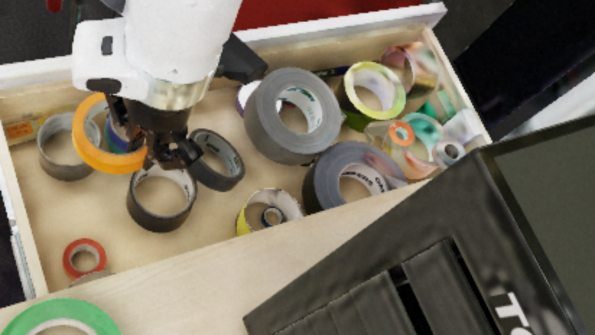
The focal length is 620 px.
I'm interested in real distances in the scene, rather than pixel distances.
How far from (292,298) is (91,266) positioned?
35.4 centimetres

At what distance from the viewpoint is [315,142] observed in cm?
90.1

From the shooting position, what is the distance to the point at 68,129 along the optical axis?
833mm

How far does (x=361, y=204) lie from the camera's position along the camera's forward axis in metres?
0.769

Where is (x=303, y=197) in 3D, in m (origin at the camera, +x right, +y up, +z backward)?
(0.009, -0.044, -0.913)

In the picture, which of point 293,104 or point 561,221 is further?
point 293,104

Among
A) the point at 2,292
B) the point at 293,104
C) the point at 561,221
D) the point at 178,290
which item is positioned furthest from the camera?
the point at 2,292

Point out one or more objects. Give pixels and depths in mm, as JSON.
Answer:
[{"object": "large grey tape roll", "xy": [322, 127], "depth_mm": 916}, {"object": "small red tape roll", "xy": [96, 247], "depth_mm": 762}, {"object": "orange tape", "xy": [119, 165], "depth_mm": 710}]

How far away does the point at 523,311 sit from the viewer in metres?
0.300

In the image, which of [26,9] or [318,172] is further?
[26,9]

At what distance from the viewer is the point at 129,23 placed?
52.5cm

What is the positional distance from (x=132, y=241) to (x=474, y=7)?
6.362 ft

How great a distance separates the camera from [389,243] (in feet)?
1.259

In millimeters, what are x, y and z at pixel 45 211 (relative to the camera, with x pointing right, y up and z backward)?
(-325, -57, -779)

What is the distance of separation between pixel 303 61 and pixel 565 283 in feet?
2.408

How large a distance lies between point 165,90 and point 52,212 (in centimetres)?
33.3

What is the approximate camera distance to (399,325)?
372mm

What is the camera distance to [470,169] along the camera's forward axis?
0.309 metres
